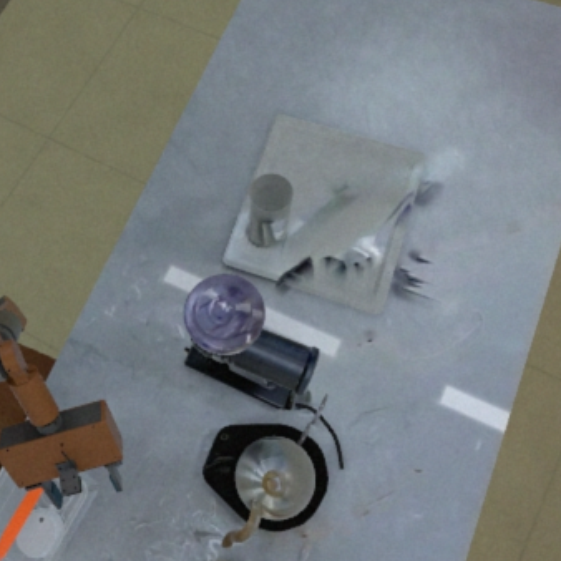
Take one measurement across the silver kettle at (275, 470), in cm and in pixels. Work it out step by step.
Physical span ≈ 13.9 cm
Edges: (237, 463), (315, 478)
Apparent span = sqrt((315 - 237)^2 + (478 - 463)^2) = 79 px
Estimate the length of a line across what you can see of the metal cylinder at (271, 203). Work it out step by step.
Physical span ≈ 15.2 cm
Edges: (271, 172), (271, 241)
Apparent span = 241 - 172 = 69 px
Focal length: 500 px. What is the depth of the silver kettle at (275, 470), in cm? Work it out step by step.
Distance from the camera = focal length * physical span / apparent span = 500 * 13.9 / 79 = 88.0 cm
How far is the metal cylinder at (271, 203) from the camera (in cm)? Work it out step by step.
Distance from the camera = focal length * physical span / apparent span = 500 * 15.2 / 69 = 110.1 cm
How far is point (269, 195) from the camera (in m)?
1.064
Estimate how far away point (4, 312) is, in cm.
78.6
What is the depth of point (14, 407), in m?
1.690
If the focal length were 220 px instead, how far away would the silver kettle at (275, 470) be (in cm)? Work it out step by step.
Distance from the camera = focal length * physical span / apparent span = 220 * 13.9 / 79 = 38.7 cm
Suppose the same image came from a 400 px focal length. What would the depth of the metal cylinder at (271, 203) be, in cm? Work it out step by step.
Distance from the camera = focal length * physical span / apparent span = 400 * 15.2 / 69 = 88.1 cm
